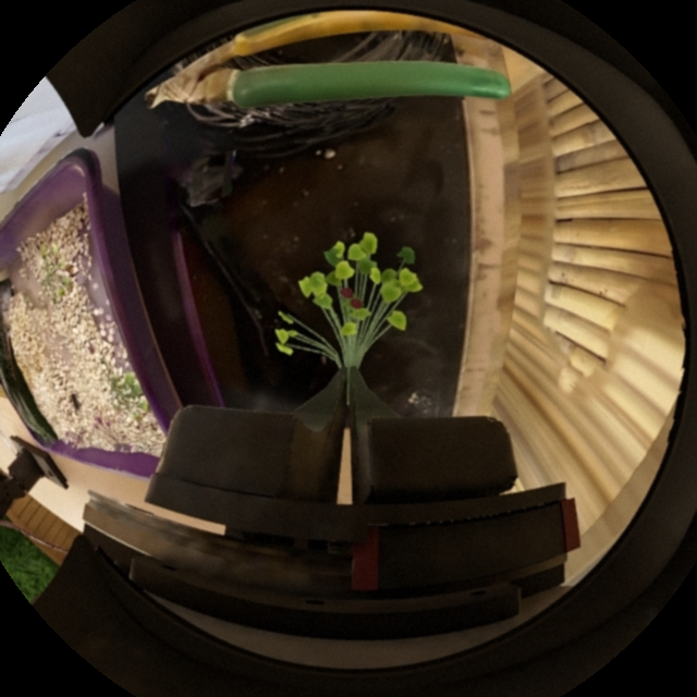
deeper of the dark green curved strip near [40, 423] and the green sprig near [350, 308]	dark green curved strip
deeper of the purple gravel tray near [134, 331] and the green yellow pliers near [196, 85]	purple gravel tray
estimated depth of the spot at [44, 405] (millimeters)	174
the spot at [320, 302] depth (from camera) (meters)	0.13
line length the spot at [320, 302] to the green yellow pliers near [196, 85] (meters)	0.12
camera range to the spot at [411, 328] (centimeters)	14
